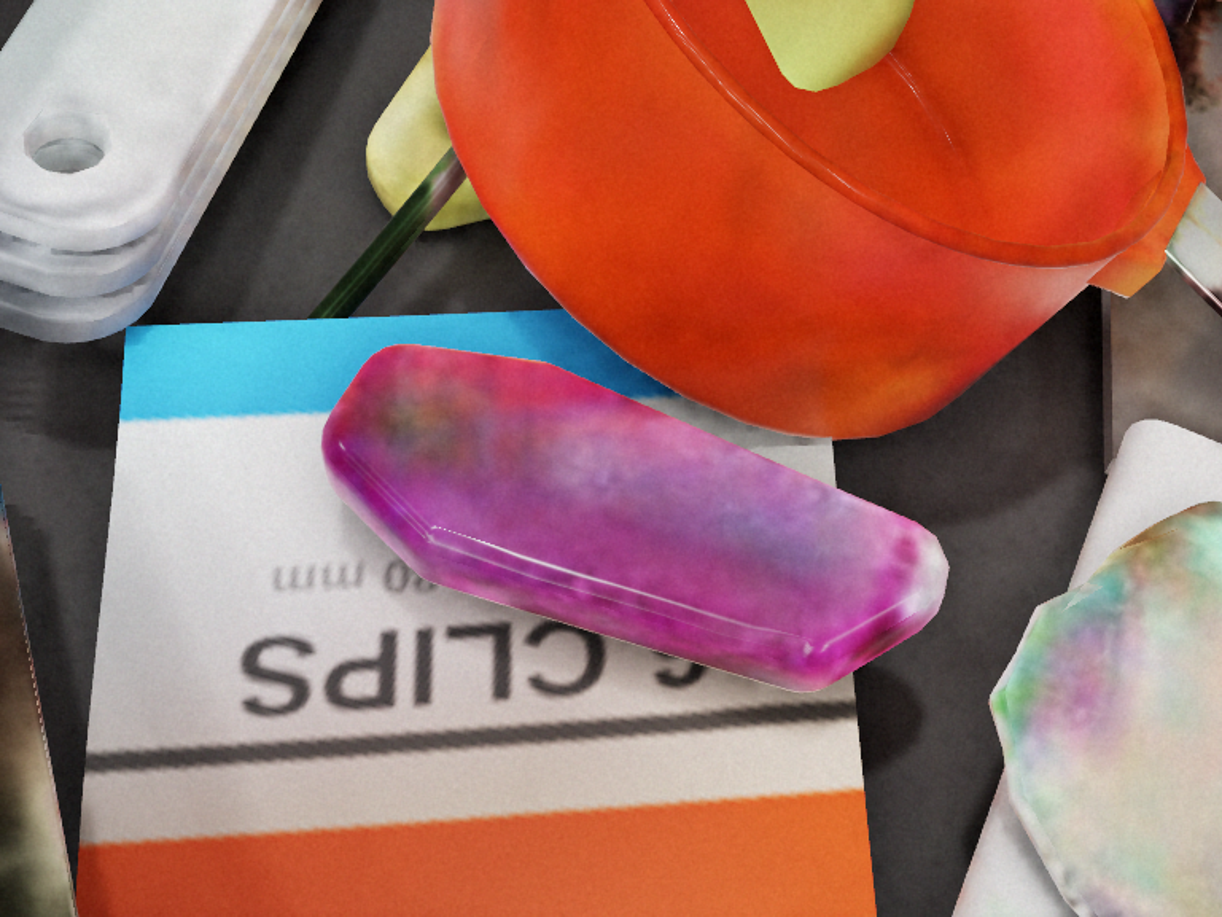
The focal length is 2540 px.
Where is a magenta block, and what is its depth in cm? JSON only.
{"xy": [716, 548], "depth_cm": 23.3}
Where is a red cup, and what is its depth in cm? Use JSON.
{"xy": [871, 320], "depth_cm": 23.9}
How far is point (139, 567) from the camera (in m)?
0.245
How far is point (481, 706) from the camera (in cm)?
24.2
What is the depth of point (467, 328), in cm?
25.8
